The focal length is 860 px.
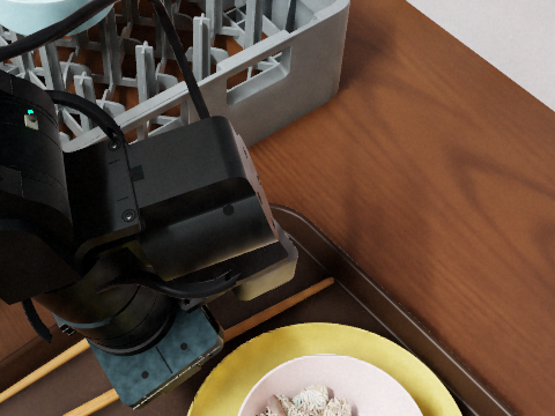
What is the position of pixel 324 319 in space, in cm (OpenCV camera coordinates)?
(3.4, 8.0, 61.7)

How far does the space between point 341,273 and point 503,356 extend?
129mm

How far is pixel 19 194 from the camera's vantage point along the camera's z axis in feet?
1.054

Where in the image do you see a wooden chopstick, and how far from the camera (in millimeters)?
(325,283), 629 millimeters

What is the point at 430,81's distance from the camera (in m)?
0.770

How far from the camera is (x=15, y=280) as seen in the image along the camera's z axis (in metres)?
0.356

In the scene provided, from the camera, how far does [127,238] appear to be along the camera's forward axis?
0.386 m

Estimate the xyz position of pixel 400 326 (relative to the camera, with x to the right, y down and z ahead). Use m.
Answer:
(0.087, 0.084, 0.610)

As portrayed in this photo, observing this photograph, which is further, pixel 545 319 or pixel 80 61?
pixel 80 61

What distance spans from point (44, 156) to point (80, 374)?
0.272 metres

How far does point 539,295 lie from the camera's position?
0.649 meters

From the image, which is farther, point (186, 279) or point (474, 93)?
point (474, 93)

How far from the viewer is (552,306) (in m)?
0.644

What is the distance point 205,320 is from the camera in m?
0.481

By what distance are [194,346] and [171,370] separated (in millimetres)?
18

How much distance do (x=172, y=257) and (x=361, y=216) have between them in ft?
0.999

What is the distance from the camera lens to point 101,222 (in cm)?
37.3
